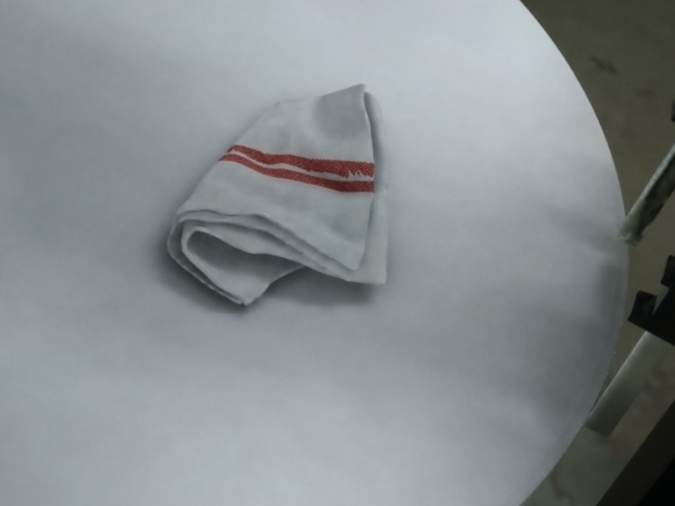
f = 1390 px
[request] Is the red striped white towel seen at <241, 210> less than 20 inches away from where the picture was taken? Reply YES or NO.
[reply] NO
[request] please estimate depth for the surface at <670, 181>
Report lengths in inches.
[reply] 41 inches or so.
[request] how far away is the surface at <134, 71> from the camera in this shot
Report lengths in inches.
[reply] Roughly 44 inches from the viewpoint.
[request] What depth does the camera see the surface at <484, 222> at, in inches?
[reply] The camera is 43 inches from the surface at <484, 222>.
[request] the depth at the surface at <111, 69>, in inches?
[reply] 44 inches from the camera.
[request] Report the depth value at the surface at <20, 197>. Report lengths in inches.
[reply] The camera is 40 inches from the surface at <20, 197>.
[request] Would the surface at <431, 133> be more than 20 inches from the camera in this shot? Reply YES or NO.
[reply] YES
